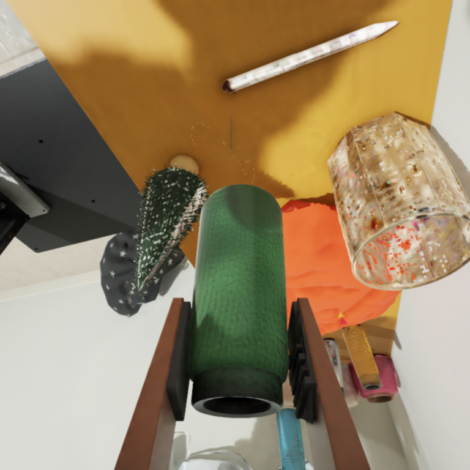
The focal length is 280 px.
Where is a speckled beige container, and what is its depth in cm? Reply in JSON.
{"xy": [380, 155], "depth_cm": 21.9}
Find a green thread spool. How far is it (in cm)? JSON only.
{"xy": [232, 272], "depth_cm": 11.2}
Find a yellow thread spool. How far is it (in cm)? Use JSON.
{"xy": [365, 353], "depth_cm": 49.1}
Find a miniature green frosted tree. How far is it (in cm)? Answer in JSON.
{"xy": [180, 189], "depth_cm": 23.4}
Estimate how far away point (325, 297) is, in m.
0.364
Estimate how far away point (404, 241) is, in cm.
26.1
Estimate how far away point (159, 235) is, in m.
0.207
